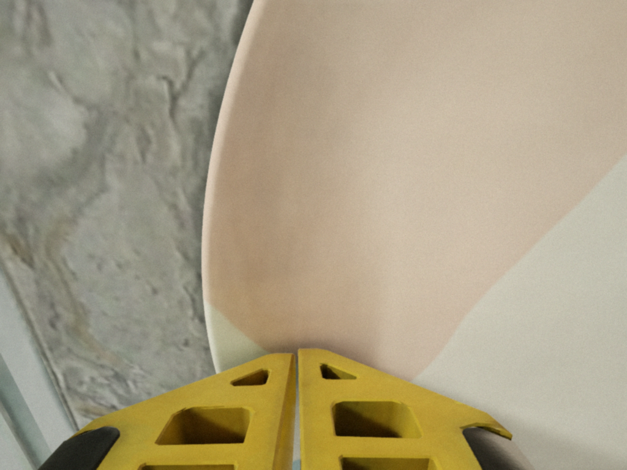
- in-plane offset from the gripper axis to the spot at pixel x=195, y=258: 1.8 cm to the left / 2.2 cm up
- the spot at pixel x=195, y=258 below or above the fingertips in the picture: above
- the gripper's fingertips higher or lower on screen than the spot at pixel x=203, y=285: lower
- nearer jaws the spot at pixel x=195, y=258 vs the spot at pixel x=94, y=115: the spot at pixel x=195, y=258
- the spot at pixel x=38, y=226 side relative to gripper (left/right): left
